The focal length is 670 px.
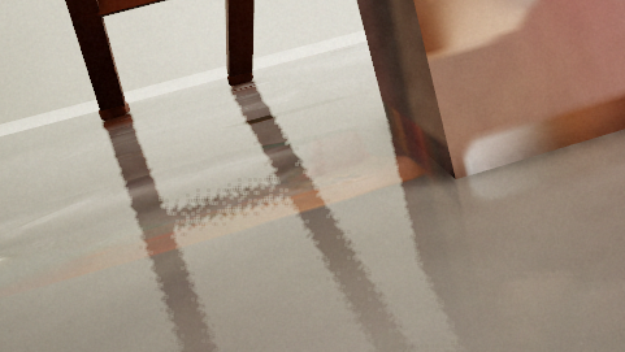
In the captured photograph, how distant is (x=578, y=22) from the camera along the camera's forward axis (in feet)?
0.537

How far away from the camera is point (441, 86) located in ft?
0.532

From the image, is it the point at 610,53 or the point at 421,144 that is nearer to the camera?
the point at 610,53

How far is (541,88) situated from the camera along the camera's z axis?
0.166 metres

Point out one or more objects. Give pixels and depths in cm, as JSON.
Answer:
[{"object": "folding wooden chair", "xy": [238, 9], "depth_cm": 76.0}]

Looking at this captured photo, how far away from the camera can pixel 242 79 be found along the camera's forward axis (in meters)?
0.850

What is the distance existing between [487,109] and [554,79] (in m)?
0.019

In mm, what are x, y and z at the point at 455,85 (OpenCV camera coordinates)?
(35, -23, 162)

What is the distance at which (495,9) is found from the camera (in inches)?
6.31

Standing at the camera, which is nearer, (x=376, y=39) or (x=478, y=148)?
(x=478, y=148)

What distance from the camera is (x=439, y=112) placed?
0.536 ft

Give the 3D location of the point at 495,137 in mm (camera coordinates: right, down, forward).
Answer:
(47, -10, 166)

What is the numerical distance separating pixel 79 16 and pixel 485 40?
0.630 m

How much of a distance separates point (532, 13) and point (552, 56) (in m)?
0.012

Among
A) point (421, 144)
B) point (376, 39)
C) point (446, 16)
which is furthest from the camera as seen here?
point (376, 39)

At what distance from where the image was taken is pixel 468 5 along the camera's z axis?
159 mm

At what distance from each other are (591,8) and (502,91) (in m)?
0.031

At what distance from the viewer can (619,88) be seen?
16.8 centimetres
